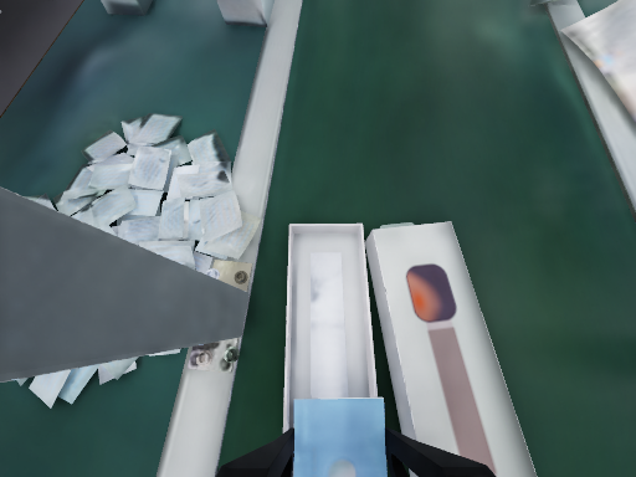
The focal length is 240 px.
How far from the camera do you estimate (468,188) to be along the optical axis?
0.276 m

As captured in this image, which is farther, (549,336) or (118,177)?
(118,177)

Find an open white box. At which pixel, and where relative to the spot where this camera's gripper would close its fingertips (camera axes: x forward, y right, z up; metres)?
[347, 352], offset (0.051, 0.011, 0.031)

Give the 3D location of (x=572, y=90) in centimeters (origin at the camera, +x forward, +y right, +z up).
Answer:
(33.4, 35.6, 20.8)

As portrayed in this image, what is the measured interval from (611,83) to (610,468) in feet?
1.447

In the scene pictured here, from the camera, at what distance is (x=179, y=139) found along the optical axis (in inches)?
11.15

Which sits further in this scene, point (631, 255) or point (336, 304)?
point (631, 255)

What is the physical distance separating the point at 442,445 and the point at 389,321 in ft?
0.275

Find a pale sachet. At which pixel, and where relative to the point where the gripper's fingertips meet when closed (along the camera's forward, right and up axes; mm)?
(144, 172), offset (104, -199, 198)

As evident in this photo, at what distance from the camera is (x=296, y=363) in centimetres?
19.8

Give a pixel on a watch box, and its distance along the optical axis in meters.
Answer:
(481, 413), 0.168 meters

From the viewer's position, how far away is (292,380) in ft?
0.636

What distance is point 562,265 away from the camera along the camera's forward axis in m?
0.245

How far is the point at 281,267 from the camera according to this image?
24.1cm

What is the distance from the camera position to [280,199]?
26.8cm

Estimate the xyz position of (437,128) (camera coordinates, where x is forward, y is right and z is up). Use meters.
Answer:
(0.306, 0.154, 0.141)

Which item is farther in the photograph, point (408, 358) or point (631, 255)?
point (631, 255)

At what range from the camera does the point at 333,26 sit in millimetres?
376

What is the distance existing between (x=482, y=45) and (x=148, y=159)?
0.496m

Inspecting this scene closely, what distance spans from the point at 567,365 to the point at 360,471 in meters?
0.209
